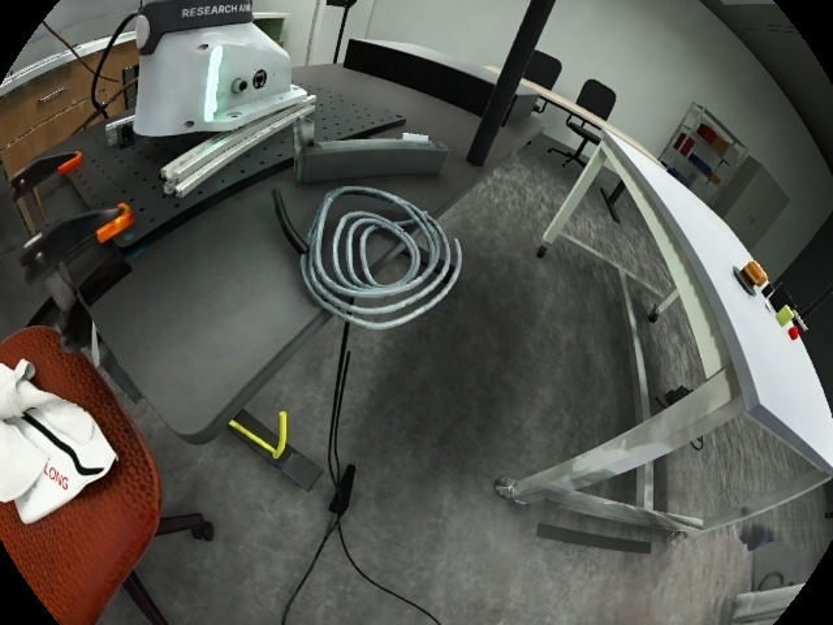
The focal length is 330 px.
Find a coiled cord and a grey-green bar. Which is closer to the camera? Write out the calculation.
Coiled cord: pixel (316, 245), depth ≈ 21.6 cm
Grey-green bar: pixel (362, 156), depth ≈ 29.9 cm
Comparison: 21.6 < 29.9
Closer: coiled cord
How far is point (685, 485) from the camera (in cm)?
102.3
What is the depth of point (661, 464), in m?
1.07
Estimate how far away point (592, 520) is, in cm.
86.3
